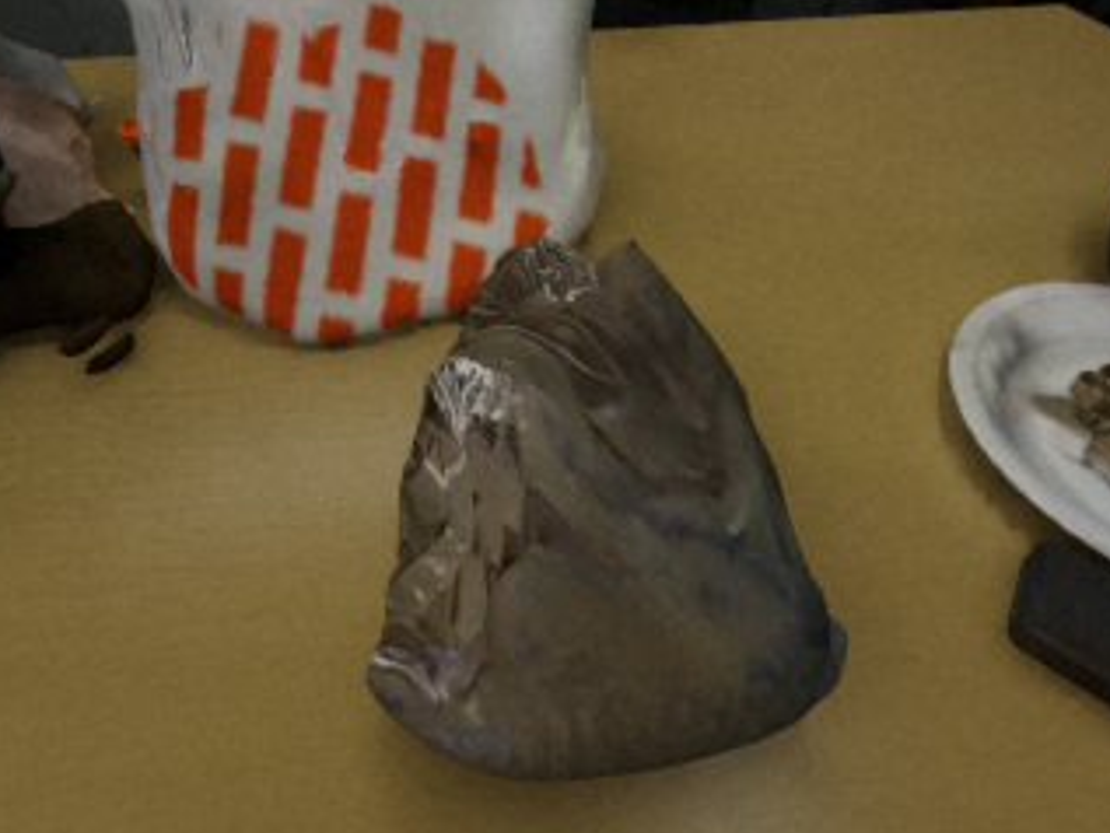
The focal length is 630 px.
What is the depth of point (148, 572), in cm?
30.2
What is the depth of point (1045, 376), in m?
0.375
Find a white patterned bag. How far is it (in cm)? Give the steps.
Pixel: (372, 124)
Edges: (140, 126), (594, 117)
Span in pixels = √((594 − 140)² + (126 − 117)²) = 454 px
Actual span ≈ 30.5 cm
Depth = focal length × actual span ÷ span in pixels = 630 × 30.5 ÷ 454 = 42.3 cm
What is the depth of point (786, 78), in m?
0.692
